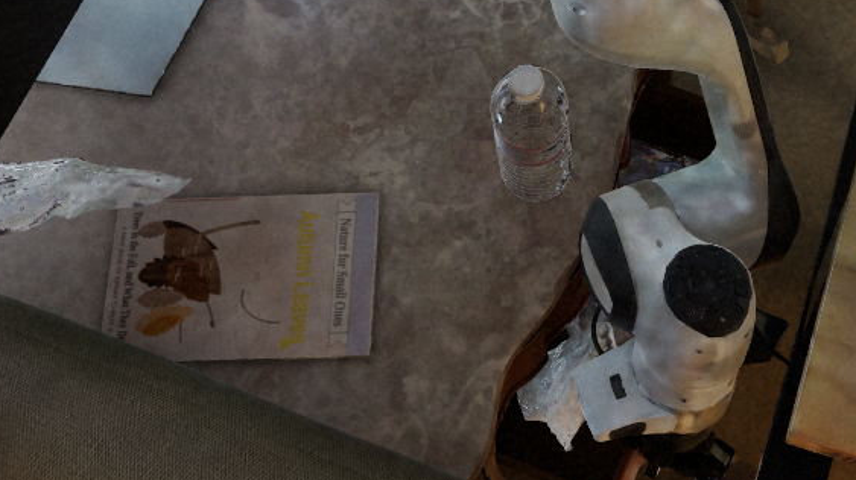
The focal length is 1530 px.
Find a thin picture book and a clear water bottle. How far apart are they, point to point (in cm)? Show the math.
Thin picture book: pixel (269, 303), depth ≈ 132.9 cm
Clear water bottle: pixel (537, 135), depth ≈ 123.0 cm
Offset across the image ≈ 27.8 cm
Depth offset = 132.9 - 123.0 = 9.9 cm
Straight-line distance = sqrt(offset across the image^2 + depth offset^2) = sqrt(27.8^2 + 9.9^2) = 29.5 cm
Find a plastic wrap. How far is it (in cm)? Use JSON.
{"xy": [70, 183], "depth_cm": 135.2}
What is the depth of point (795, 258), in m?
1.910
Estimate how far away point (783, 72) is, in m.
2.024
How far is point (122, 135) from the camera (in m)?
1.408
